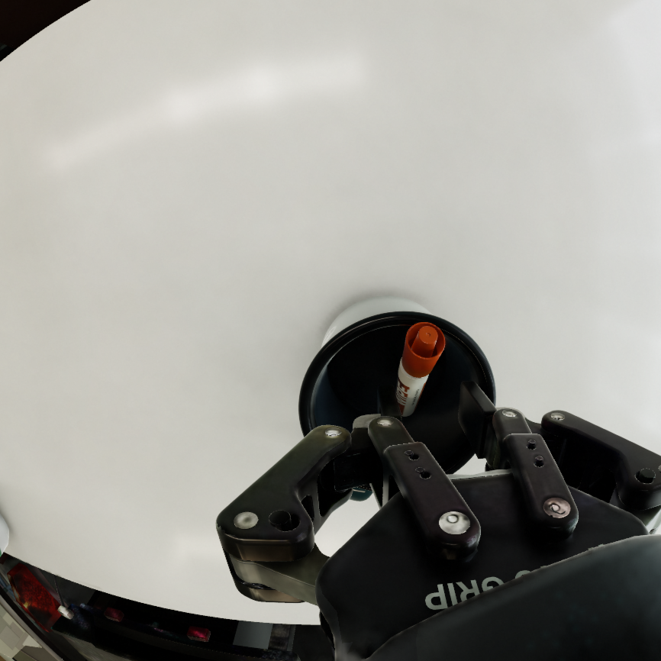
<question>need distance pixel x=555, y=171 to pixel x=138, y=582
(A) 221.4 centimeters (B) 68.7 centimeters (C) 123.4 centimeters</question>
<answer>B</answer>
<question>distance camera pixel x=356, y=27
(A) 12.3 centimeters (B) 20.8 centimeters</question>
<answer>B</answer>
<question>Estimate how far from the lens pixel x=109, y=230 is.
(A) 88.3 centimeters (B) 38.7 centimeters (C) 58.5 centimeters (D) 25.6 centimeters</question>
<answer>D</answer>
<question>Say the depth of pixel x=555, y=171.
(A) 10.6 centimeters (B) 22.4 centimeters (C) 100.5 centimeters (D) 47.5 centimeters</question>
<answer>B</answer>
